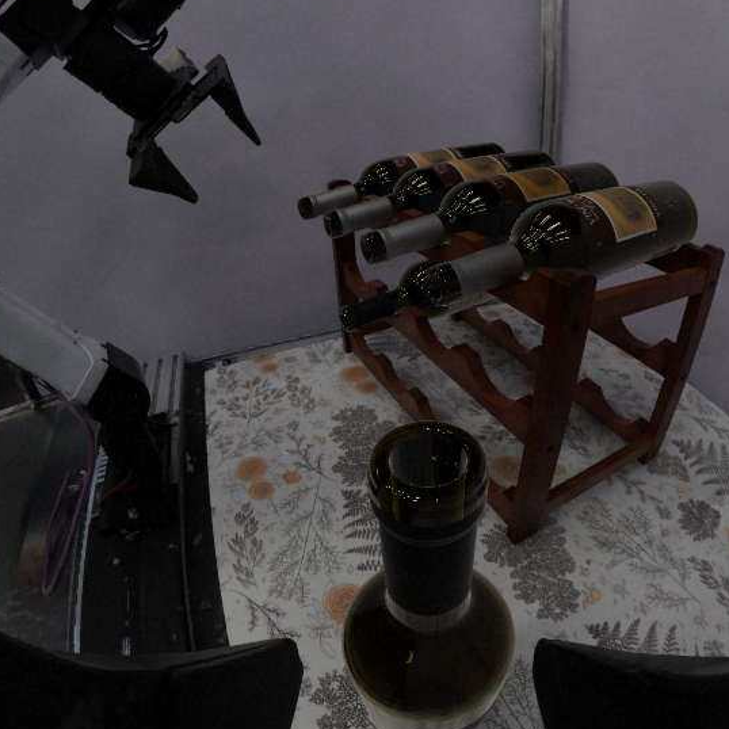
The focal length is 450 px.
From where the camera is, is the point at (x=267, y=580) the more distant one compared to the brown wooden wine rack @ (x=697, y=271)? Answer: Yes
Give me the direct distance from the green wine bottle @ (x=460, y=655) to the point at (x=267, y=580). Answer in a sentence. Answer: The straight-line distance between the green wine bottle @ (x=460, y=655) and the point at (x=267, y=580) is 306 millimeters.
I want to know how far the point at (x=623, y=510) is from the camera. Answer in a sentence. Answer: The point at (x=623, y=510) has a depth from the camera of 408 millimeters.
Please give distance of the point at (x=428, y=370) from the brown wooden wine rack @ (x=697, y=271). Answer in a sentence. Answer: The vector from the point at (x=428, y=370) to the brown wooden wine rack @ (x=697, y=271) has a length of 407 millimeters.
